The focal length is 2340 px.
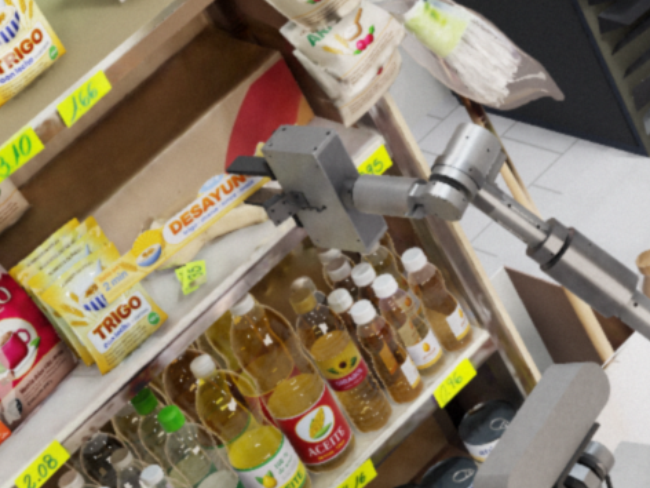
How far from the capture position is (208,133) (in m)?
2.933

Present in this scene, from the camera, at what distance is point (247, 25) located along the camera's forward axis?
3062 mm

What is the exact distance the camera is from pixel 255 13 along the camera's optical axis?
3.022m

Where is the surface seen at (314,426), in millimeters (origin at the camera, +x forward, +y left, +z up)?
(2967, 13, -231)

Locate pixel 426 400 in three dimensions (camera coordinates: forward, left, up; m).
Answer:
(3.065, -0.132, -0.205)

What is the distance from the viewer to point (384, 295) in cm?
300.7

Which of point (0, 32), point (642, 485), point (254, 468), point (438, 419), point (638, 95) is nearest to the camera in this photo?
point (642, 485)

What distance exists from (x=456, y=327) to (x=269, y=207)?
1.694 feet

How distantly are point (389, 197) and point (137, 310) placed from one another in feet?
1.315

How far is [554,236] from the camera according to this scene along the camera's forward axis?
253.9cm

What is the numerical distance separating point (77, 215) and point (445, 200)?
0.571m

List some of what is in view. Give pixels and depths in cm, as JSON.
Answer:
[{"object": "small oil bottle", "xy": [451, 332], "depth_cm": 307.1}, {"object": "long yellow packaging", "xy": [219, 203], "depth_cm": 271.6}, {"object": "large oil bottle", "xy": [260, 338], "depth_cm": 289.4}]

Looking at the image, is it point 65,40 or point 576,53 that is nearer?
point 65,40

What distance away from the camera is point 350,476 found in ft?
9.875

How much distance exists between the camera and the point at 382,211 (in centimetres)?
256.4

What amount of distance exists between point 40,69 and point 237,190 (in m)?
0.265

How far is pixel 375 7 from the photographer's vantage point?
110.37 inches

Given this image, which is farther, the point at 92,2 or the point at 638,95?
the point at 638,95
